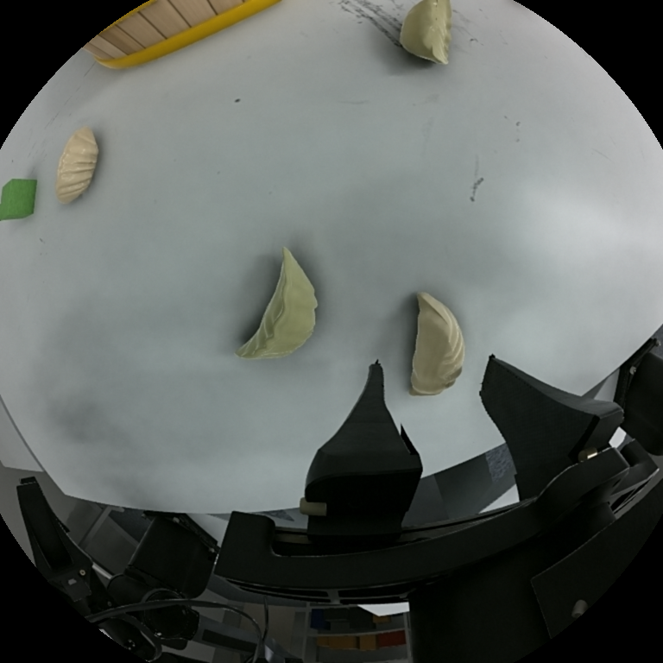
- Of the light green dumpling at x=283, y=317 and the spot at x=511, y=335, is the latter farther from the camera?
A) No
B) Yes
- B
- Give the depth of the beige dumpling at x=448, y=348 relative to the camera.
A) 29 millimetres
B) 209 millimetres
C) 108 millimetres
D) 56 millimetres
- C
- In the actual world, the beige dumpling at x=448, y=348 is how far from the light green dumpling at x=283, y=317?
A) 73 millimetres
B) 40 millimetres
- A
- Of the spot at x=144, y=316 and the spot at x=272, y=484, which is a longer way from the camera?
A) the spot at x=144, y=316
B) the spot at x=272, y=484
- B
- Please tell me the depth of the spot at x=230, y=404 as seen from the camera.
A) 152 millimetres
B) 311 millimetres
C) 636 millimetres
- A
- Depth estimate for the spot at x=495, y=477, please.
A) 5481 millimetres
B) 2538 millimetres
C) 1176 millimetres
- C
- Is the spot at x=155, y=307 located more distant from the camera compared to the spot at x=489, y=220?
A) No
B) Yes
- B
